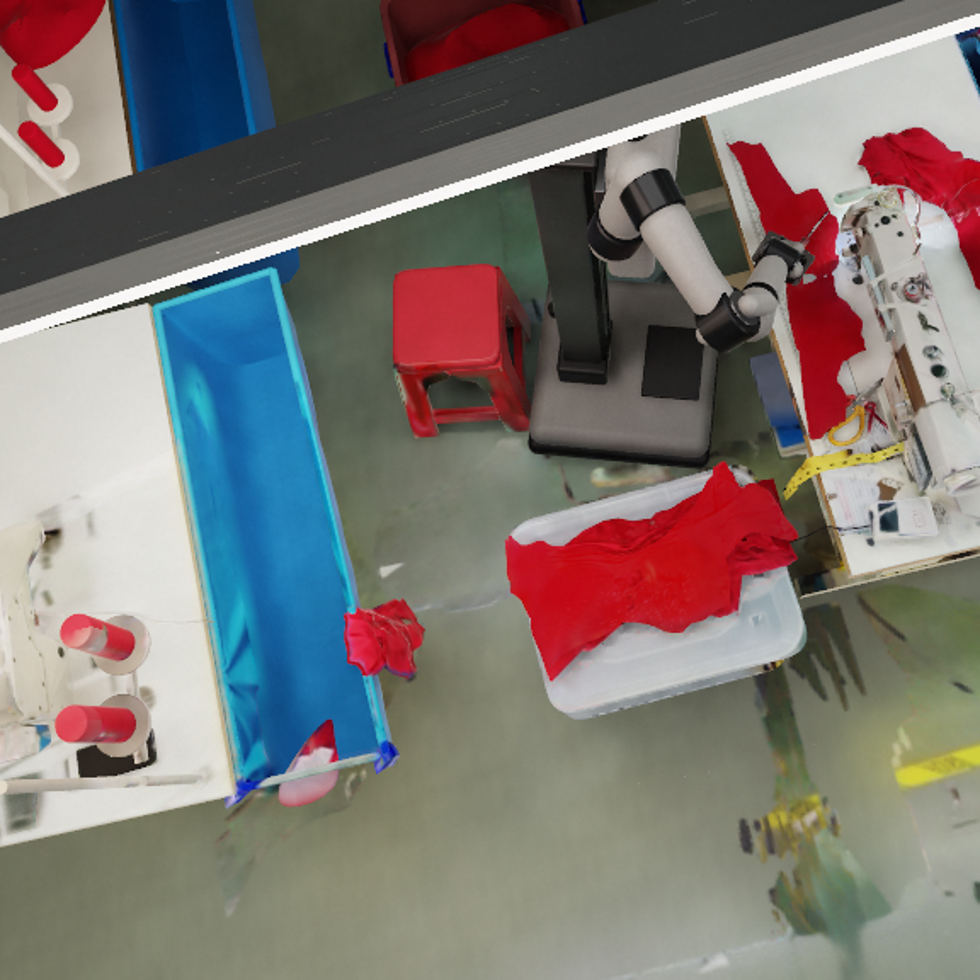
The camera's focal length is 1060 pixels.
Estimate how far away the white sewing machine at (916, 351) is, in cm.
202.0
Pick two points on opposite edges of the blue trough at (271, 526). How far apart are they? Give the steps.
True span: about 30.4 cm
Endpoints: (194, 543), (338, 512)
Apparent span = sqrt((338 - 194)^2 + (543 - 512)^2) = 147 px
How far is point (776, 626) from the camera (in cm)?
213.0
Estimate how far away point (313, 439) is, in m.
2.23
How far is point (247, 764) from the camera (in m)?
2.13
